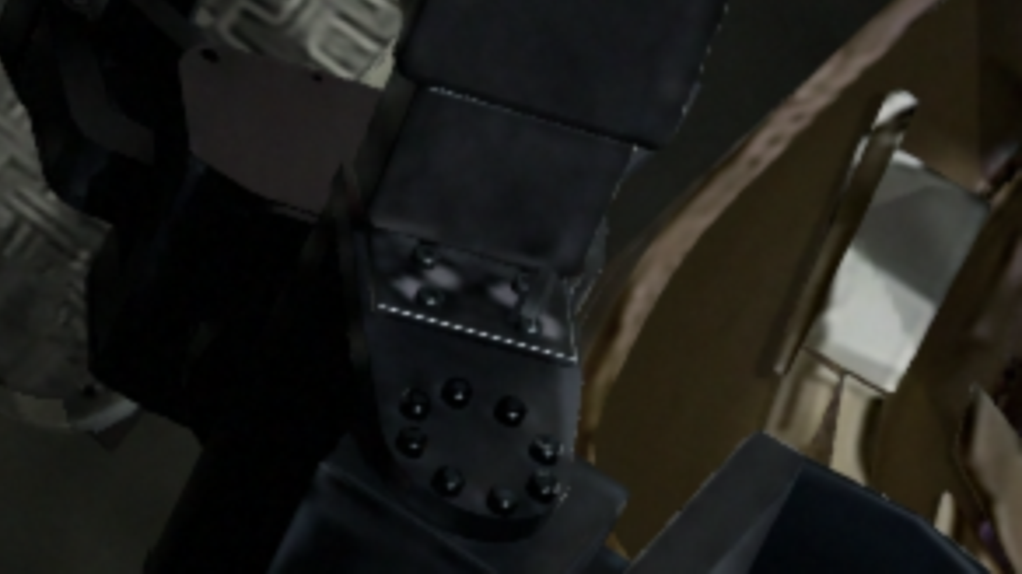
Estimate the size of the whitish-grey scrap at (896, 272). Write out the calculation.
Physical span ≈ 5.4 cm
Edge pixels: (848, 370), (944, 177)
Span in pixels = sqrt((944 - 848)^2 + (370 - 177)^2) = 216 px
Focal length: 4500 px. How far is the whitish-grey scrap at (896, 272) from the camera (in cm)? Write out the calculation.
Depth = focal length * physical span / span in pixels = 4500 * 5.4 / 216 = 112.5 cm
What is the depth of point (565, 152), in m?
0.754
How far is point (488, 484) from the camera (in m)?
0.718
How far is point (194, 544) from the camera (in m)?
0.810
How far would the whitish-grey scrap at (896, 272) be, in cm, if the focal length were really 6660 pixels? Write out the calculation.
Depth = focal length * physical span / span in pixels = 6660 * 5.4 / 216 = 166.5 cm
